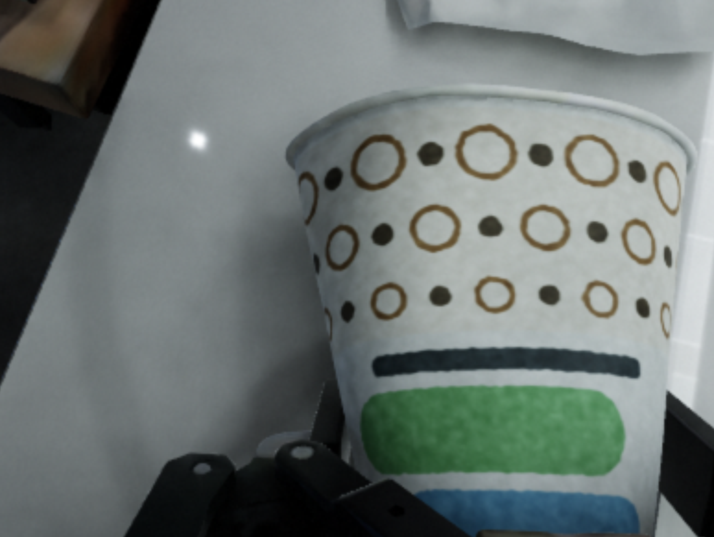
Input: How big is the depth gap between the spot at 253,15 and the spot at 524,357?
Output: ~0.093 meters
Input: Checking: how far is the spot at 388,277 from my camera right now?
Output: ~0.124 meters
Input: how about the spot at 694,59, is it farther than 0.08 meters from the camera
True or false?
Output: true
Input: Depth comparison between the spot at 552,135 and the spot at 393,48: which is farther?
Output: the spot at 393,48
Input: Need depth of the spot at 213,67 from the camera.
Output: ~0.201 meters
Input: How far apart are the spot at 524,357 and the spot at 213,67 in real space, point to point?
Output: ~0.152 meters
